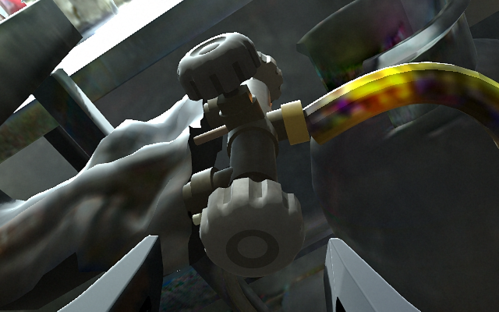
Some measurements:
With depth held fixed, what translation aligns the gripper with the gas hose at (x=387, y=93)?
right 0.051 metres / up 0.020 metres
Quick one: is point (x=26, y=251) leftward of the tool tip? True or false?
true
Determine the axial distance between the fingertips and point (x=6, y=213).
0.080 metres
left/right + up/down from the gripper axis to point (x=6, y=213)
left 0.116 metres / down 0.049 metres
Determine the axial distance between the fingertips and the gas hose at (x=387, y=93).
0.060 metres
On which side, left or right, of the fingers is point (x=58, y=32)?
left
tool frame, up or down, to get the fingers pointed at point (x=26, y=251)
down
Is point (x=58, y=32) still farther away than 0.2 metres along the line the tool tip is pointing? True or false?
true
